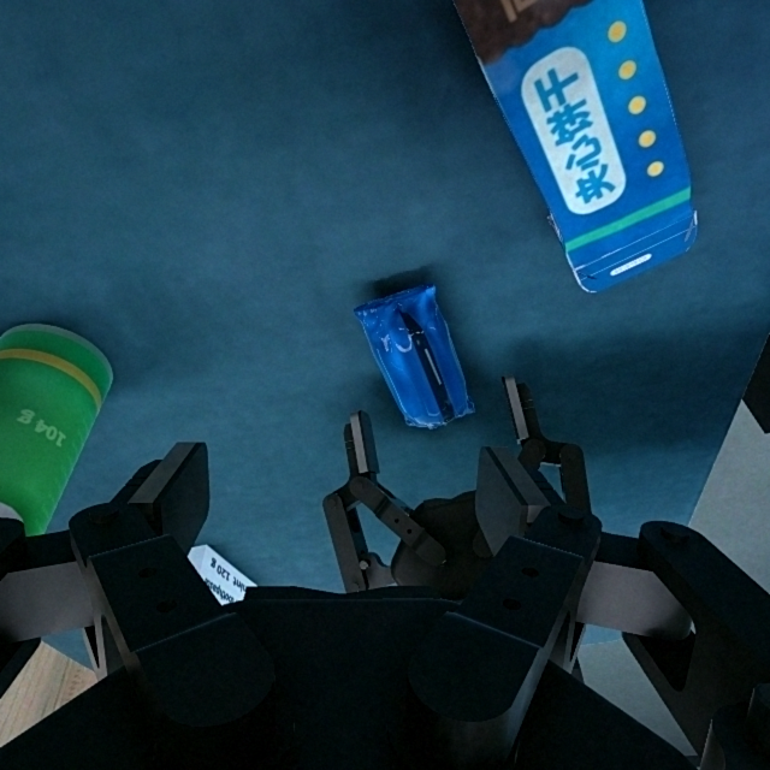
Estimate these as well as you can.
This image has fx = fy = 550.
Prompt: Which direction along the image's vertical axis must the gripper shift to point at the cookie box located at (x=634, y=220)?
Response: up

Prompt: Whether the blue packet located at (x=414, y=360) is to the gripper's right.
Response: yes

Prompt: How far is the fingertip position from point (x=146, y=220)? (in m)
Response: 0.193 meters

Prompt: Point (x=258, y=146) is the target. How far do I shift sideways and vertically to align? (in m)
Response: left by 0.038 meters / up by 0.102 meters

